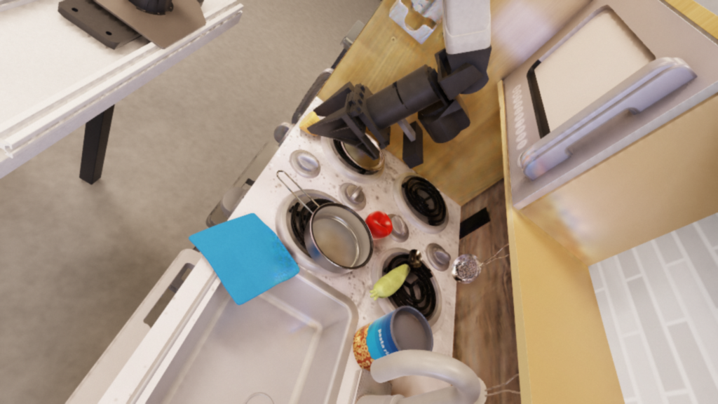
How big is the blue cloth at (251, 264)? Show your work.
Real size ≈ 9.8 cm
Edge pixels: (222, 223), (269, 288)
Apparent size = √((269 − 222)² + (288 − 223)²) = 80 px
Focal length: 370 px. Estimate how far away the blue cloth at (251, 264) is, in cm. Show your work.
Depth = focal length × real size ÷ apparent size = 370 × 9.8 ÷ 80 = 45.3 cm
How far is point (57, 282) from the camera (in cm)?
82.8
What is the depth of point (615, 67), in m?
0.391
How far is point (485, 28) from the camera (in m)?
0.461
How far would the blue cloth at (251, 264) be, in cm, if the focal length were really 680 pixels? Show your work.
Depth = focal length × real size ÷ apparent size = 680 × 9.8 ÷ 80 = 83.3 cm
